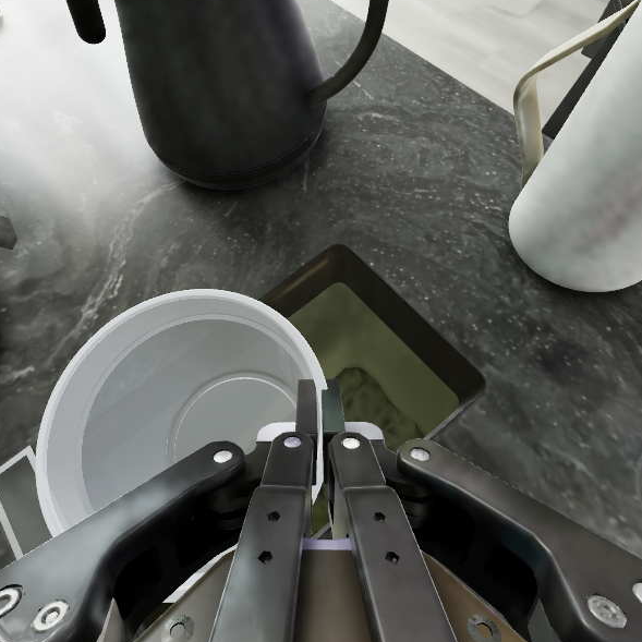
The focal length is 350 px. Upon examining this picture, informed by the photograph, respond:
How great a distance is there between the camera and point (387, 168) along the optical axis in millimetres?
293

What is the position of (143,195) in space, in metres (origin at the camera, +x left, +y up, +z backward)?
(0.146, 0.099, -0.297)

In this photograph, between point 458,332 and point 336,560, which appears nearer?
point 336,560

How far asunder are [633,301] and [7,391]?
415 millimetres

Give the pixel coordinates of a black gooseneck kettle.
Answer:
[203,63]

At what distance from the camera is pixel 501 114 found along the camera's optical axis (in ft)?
1.014

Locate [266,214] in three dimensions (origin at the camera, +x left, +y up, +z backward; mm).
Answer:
(42, 79, -281)

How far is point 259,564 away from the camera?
0.057 m

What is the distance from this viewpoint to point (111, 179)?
0.307 m

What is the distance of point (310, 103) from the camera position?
0.269 meters

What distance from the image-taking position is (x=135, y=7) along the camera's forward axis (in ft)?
0.696

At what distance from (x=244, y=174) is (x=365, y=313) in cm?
38.8

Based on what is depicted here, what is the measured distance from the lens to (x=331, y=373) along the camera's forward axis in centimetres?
82.8

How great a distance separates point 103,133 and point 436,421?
0.653 m

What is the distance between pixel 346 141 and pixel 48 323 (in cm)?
26.9

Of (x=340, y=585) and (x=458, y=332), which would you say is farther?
(x=458, y=332)

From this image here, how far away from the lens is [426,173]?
288 millimetres
